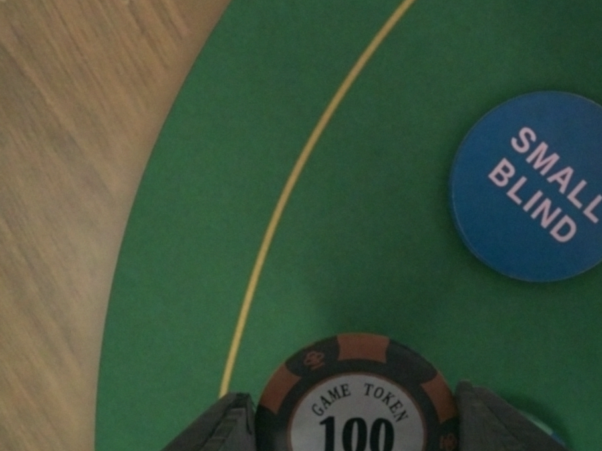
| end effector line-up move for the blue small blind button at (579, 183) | right by 58 millimeters, up by 35 millimeters |
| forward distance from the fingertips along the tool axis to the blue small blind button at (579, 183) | 45 millimeters |
